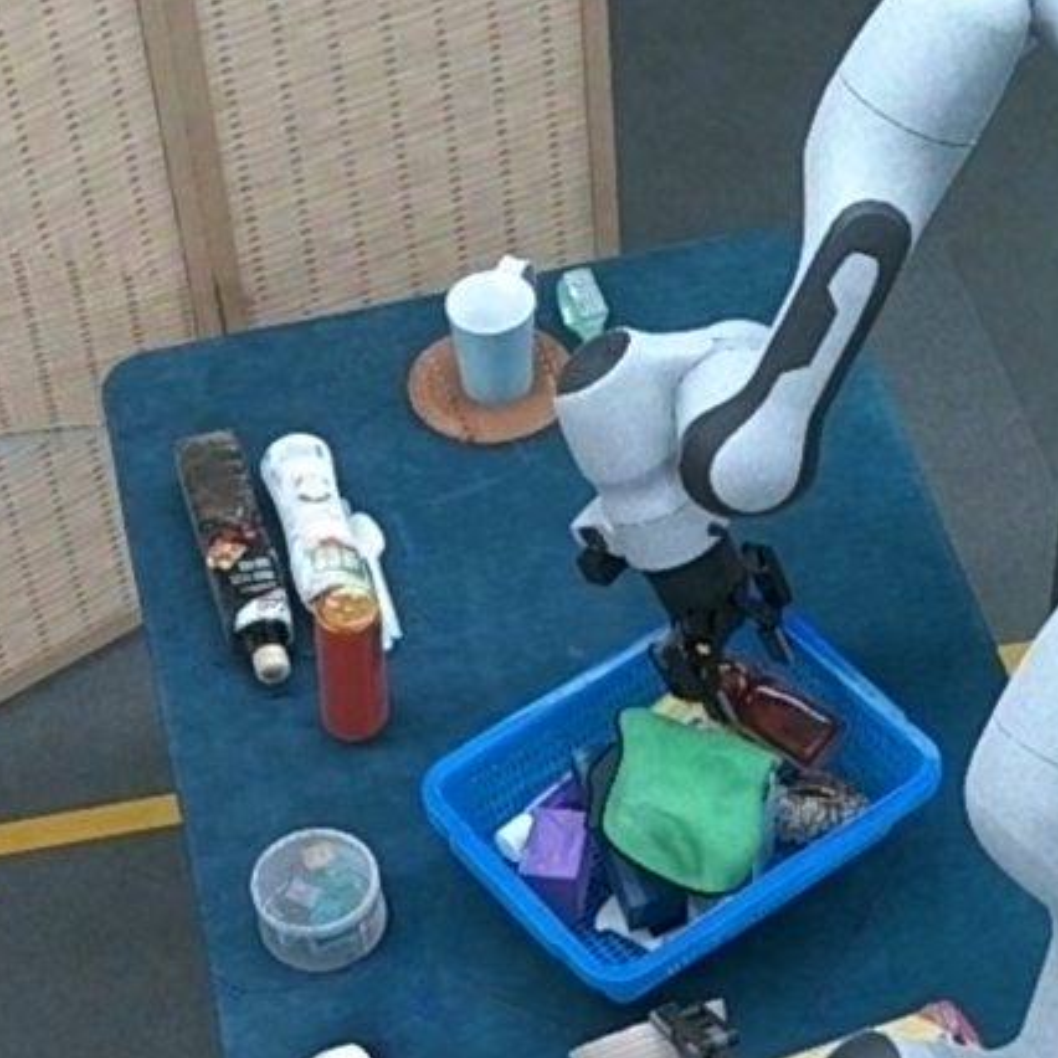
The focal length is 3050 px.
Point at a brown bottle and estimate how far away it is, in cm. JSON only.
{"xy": [773, 718], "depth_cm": 245.5}
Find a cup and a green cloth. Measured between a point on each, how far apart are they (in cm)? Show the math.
Cup: at (473, 311), depth ≈ 283.2 cm
Green cloth: at (684, 818), depth ≈ 238.4 cm
Difference in the image plane ≈ 48.3 cm
Depth difference = 283.2 − 238.4 = 44.8 cm
Straight-line distance = √(difference in the image plane² + depth difference²) = √(48.3² + 44.8²) = 65.9 cm
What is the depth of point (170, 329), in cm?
339.5
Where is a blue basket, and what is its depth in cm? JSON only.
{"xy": [746, 907], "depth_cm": 234.3}
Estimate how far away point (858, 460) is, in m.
2.747
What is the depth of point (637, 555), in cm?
237.6
